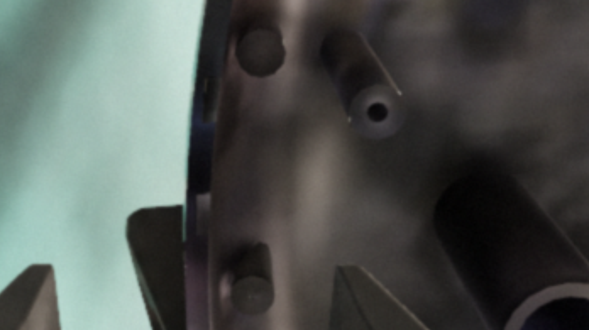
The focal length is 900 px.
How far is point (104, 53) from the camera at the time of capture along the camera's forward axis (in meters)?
0.332

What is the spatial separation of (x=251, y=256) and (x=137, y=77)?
22.6cm

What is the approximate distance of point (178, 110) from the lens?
41.7 centimetres

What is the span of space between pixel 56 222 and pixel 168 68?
0.373 feet

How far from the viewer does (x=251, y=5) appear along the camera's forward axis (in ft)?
0.452

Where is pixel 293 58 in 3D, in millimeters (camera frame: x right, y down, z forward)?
(0, -18, 149)

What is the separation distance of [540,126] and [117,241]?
0.231 metres

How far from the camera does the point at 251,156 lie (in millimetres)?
151

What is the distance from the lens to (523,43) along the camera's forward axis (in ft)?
0.515

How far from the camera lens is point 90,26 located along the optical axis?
0.318 m

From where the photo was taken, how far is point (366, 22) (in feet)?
0.498

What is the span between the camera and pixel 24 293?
0.325ft

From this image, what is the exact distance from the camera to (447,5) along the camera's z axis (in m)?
0.153

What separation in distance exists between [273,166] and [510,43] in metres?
0.045

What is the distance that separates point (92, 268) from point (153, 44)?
0.100 metres

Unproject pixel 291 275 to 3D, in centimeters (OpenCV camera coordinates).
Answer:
(-0.1, 2.0, 16.7)

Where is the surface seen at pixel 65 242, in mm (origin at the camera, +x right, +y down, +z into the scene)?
(-82, 28, 316)
